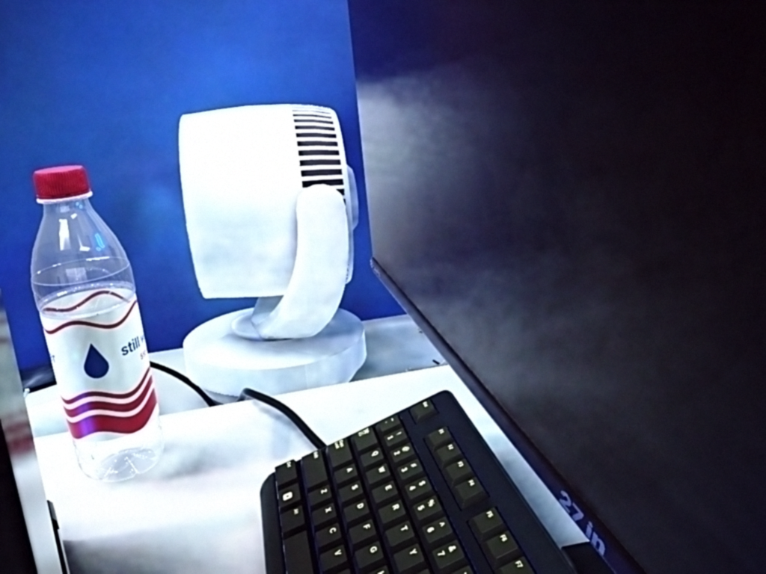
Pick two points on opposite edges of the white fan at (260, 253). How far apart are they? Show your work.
Physical size ≈ 15.3 cm
Edge pixels: (192, 257), (353, 248)
Apparent size = √((353 - 192)² + (257 - 248)²) = 161 px
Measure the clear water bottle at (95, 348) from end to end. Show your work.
Physical size ≈ 20.5 cm
Edge pixels: (65, 198), (122, 480)
Apparent size = √((122 - 65)² + (480 - 198)²) = 288 px
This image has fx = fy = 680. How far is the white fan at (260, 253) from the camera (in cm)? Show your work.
Depth = focal length × physical size / apparent size = 680 × 15.3 / 161 = 64.6 cm
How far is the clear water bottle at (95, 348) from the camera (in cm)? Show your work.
Depth = focal length × physical size / apparent size = 680 × 20.5 / 288 = 48.4 cm
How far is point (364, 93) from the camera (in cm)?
43.1
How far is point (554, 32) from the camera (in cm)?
18.4
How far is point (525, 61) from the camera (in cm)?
20.4
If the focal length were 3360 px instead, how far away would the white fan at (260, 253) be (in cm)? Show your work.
Depth = focal length × physical size / apparent size = 3360 × 15.3 / 161 = 319.3 cm
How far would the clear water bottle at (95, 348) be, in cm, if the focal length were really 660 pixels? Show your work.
Depth = focal length × physical size / apparent size = 660 × 20.5 / 288 = 47.0 cm
